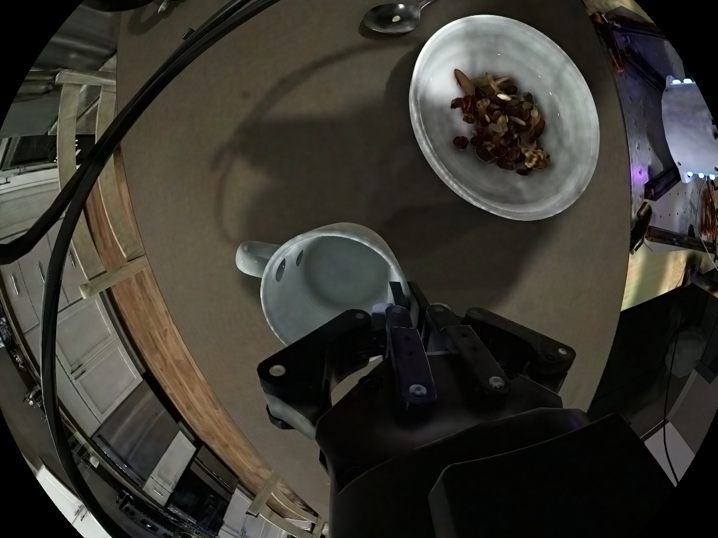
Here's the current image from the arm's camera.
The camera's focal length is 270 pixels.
Q: In three-dimensional space, how far apart are the wooden chair at (81, 250) and point (247, 221)?
A: 392 mm.
Q: I need to know which of point (345, 422) and the wooden chair at (81, 250) is farther from the camera.
A: The wooden chair at (81, 250).
Q: Between point (142, 295) and point (553, 65), which is nearer the lens?
A: Point (553, 65).
